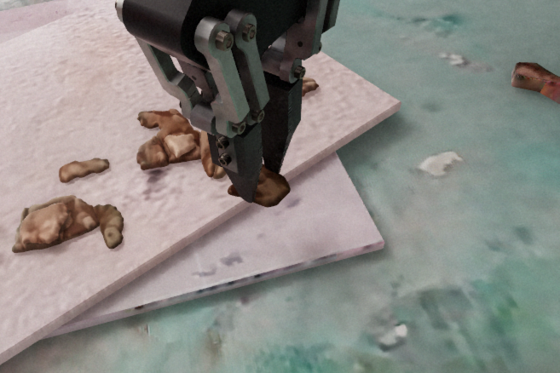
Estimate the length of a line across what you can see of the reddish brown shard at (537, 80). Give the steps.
Real size ≈ 1.8 cm
Endpoints: (534, 90), (543, 67)
Size in pixels = √((543 − 534)² + (90 − 67)²) = 25 px
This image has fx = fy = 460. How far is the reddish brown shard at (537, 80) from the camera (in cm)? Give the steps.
Depth = focal length × real size ÷ size in pixels = 460 × 1.8 ÷ 25 = 33.1 cm
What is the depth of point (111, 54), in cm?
37.1
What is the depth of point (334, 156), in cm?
29.7
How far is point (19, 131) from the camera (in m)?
0.326
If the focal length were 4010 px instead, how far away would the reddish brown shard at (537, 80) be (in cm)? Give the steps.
Depth = focal length × real size ÷ size in pixels = 4010 × 1.8 ÷ 25 = 288.7 cm
